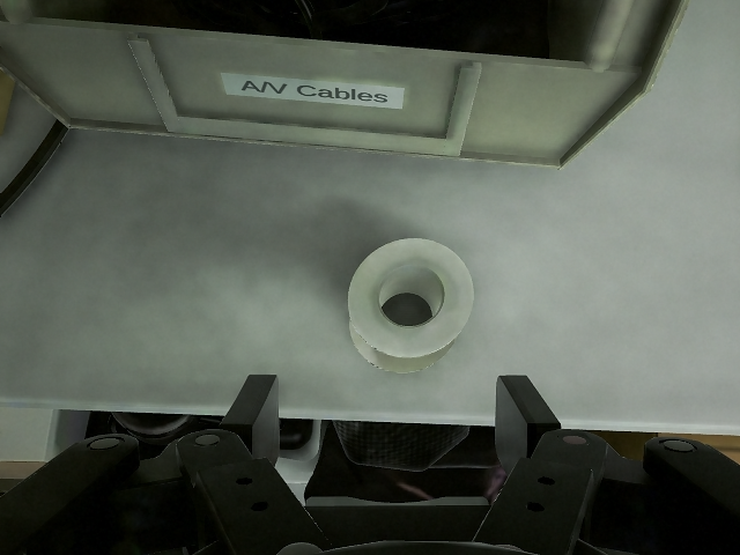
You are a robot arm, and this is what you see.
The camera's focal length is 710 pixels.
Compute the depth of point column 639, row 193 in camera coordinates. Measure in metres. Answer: I'd estimate 0.29 metres.
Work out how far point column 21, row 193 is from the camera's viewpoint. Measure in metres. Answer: Approximately 0.29 metres.
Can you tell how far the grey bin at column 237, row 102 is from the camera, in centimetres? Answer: Looks like 24 centimetres.
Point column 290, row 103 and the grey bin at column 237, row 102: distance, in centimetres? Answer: Roughly 2 centimetres in a straight line.
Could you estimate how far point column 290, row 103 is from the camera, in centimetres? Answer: I'd say 24 centimetres.
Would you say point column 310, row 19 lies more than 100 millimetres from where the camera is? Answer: yes
